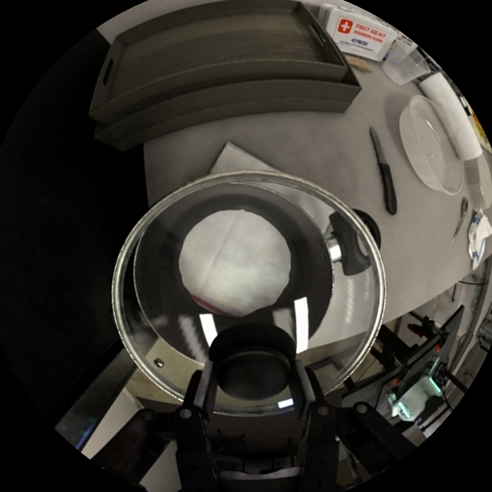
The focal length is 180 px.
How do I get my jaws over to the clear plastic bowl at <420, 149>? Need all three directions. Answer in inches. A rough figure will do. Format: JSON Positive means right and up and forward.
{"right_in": 13, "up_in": 10, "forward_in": 5}
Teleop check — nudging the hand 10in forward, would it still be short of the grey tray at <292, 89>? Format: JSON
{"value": false}
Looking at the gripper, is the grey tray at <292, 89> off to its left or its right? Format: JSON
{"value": "right"}
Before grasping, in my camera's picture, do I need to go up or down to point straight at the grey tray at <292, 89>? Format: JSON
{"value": "up"}
